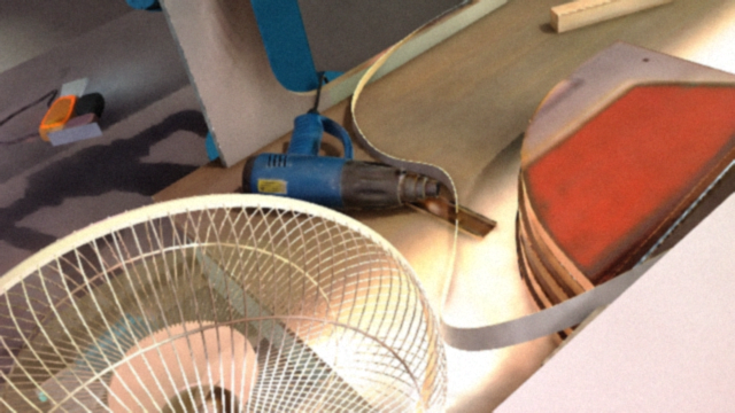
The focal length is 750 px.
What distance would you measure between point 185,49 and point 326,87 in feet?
0.88

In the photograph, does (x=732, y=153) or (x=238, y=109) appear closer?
(x=732, y=153)

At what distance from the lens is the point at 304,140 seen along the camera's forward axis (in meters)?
1.08

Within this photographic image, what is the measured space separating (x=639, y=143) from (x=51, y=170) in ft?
8.18

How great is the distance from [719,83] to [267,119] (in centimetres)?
63.8

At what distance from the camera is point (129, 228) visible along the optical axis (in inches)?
96.55

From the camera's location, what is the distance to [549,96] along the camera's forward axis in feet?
3.08

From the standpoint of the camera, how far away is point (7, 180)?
282.8cm

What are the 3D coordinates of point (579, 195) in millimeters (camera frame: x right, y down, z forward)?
(223, -11, 788)

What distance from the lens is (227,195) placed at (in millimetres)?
509

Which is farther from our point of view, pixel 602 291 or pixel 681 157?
pixel 681 157

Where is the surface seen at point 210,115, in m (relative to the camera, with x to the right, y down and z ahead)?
(-0.230, -0.134, 1.098)

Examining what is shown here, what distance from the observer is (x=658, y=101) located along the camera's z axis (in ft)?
2.91

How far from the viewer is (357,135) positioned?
114.8 centimetres

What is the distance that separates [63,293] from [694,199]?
6.468ft

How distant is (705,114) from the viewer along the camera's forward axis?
85.2 cm

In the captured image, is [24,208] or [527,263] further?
[24,208]
